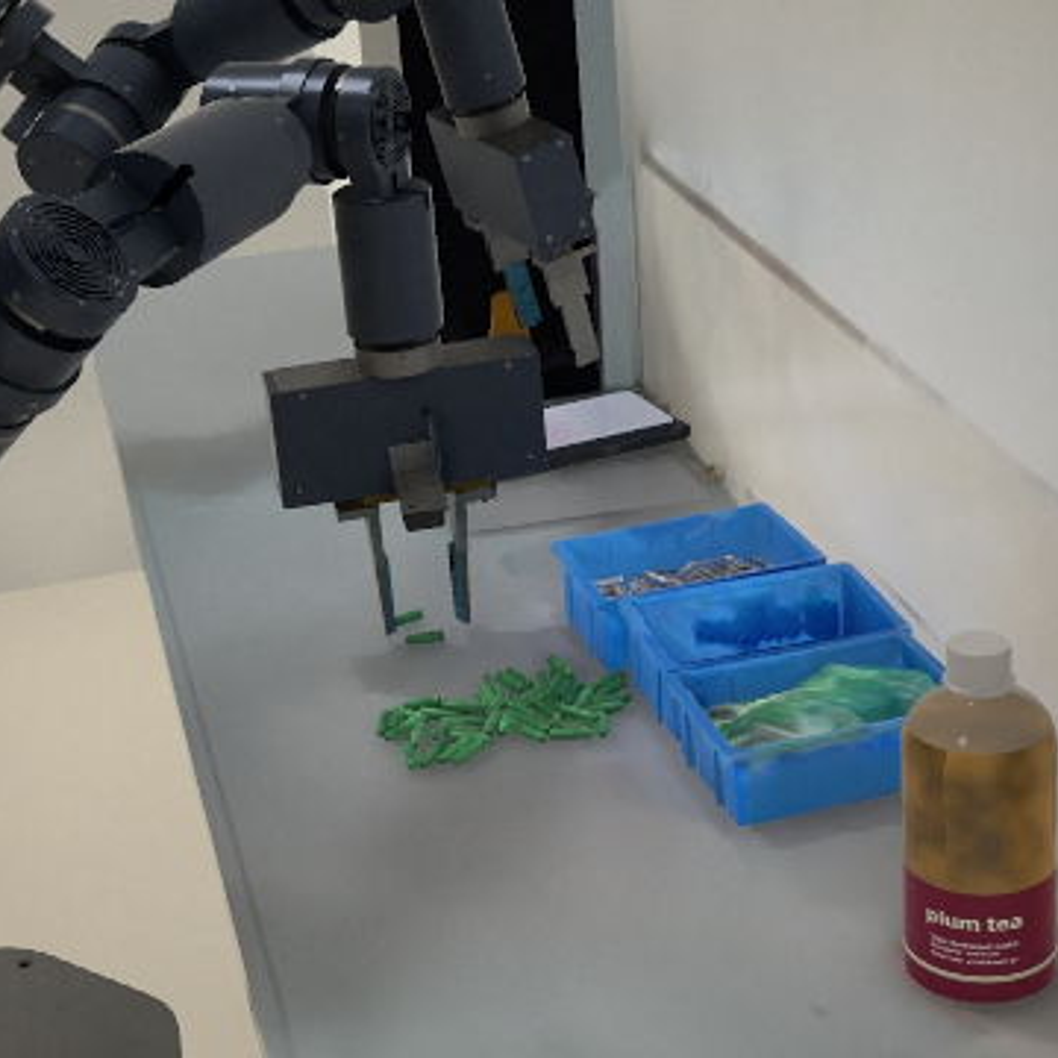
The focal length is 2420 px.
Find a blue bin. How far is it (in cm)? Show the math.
Position in the image: (686, 536)
Opposite edges: (564, 609), (825, 560)
Apparent span = √((825 - 564)² + (609 - 560)²) = 266 px
Real span ≈ 16.0 cm
Depth = focal length · real span / apparent span = 2420 · 16.0 / 266 = 145.6 cm
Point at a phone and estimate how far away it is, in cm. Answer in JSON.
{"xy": [645, 418], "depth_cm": 176.1}
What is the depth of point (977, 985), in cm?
107.6
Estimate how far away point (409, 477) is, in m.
1.424
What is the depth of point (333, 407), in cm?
140.9
